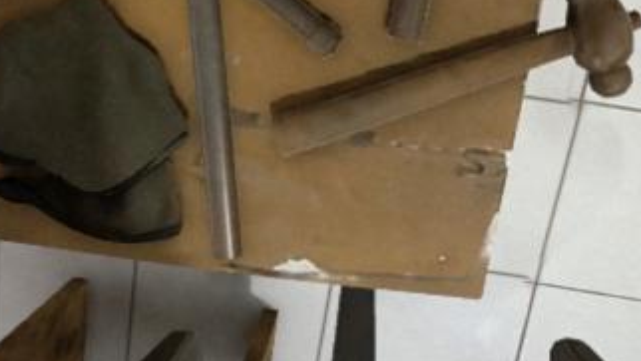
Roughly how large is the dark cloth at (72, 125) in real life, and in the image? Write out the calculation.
True span: about 15.0 cm
Opposite edges: (19, 18), (132, 243)
Span in pixels = sqrt((132 - 19)^2 + (243 - 18)^2) = 252 px
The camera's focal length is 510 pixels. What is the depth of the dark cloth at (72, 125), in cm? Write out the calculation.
Depth = focal length * true span / span in pixels = 510 * 15.0 / 252 = 30.4 cm
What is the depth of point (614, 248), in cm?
78.6
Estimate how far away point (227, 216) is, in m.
0.319
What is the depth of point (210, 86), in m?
0.302
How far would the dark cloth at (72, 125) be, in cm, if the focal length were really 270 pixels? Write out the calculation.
Depth = focal length * true span / span in pixels = 270 * 15.0 / 252 = 16.1 cm
